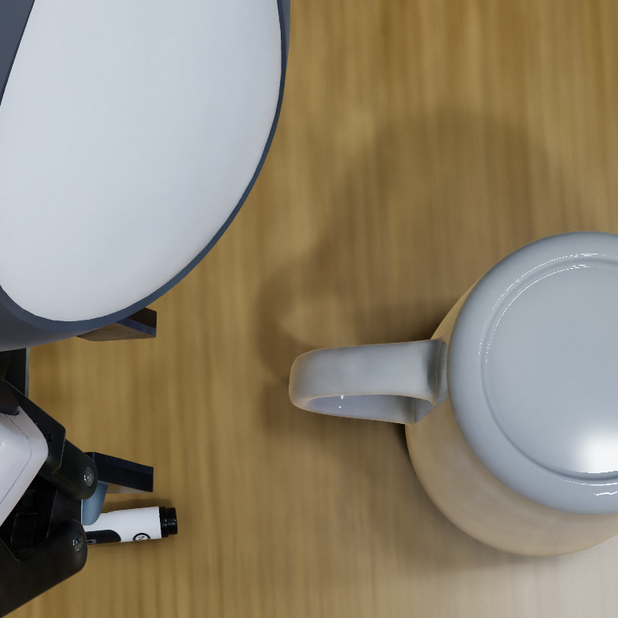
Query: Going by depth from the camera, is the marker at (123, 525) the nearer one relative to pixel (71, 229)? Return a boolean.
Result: false
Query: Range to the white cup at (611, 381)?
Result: 0.690 meters
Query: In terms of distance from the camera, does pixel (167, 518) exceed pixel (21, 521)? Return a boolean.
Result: true
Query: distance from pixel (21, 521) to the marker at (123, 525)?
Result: 0.137 meters
